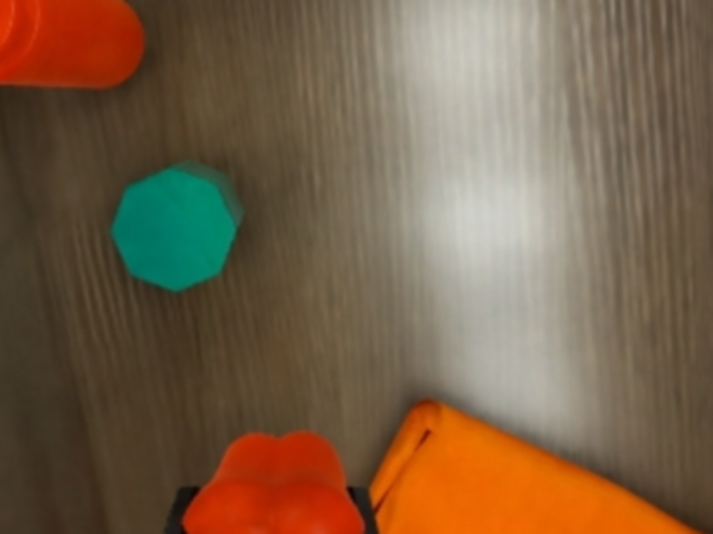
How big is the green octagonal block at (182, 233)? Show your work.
Actual size: about 3.7 cm
Edges: (156, 174), (202, 280)
Size in the image = sqrt((202 - 156)^2 + (280 - 174)^2) = 116 px
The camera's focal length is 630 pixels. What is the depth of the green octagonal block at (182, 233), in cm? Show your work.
Depth = focal length * actual size / size in the image = 630 * 3.7 / 116 = 20.1 cm
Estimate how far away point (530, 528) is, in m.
0.240
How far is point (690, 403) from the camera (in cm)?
25.2
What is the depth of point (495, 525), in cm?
24.0
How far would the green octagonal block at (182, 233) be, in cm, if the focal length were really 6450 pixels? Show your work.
Depth = focal length * actual size / size in the image = 6450 * 3.7 / 116 = 205.7 cm
